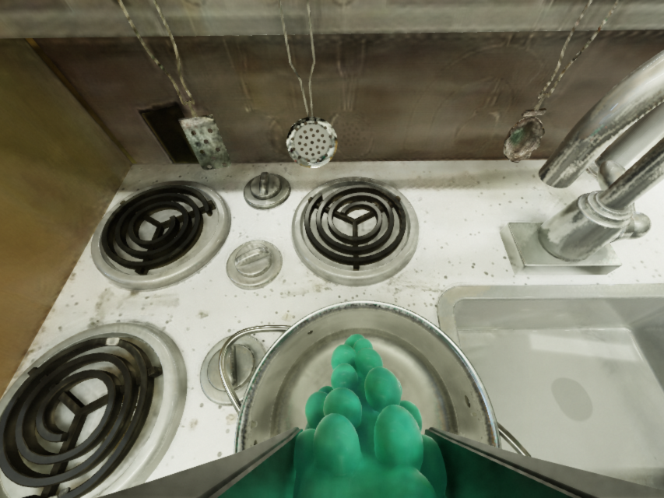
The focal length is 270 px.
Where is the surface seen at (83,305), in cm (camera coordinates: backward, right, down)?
(-26.4, -22.7, 5.2)

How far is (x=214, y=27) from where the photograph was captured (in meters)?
0.211

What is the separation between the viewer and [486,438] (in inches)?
5.26

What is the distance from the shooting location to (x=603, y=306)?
25.0 cm

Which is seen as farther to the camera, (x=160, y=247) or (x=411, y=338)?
(x=160, y=247)

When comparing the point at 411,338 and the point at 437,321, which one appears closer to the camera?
the point at 411,338

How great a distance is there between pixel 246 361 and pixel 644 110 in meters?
0.277

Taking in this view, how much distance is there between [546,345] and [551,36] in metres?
0.294

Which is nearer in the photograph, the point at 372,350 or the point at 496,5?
the point at 372,350

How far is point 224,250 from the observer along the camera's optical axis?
28.8 centimetres

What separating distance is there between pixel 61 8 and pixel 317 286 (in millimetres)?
280

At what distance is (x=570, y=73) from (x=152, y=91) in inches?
15.89

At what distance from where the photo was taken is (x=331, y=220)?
28.0cm

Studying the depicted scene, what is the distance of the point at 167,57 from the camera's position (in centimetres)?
25.3

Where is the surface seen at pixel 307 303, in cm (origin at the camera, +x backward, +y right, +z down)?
(-25.3, -2.2, 5.0)

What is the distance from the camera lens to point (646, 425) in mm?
243

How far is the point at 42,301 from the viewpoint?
0.257 m

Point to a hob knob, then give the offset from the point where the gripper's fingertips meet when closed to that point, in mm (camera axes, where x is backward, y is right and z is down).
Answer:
[248, 257], offset (-174, -85, -52)

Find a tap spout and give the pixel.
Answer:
[603,119]

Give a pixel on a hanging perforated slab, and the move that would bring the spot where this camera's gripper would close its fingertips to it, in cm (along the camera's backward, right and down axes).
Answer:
(209, 121), offset (-15.8, -11.4, -16.9)
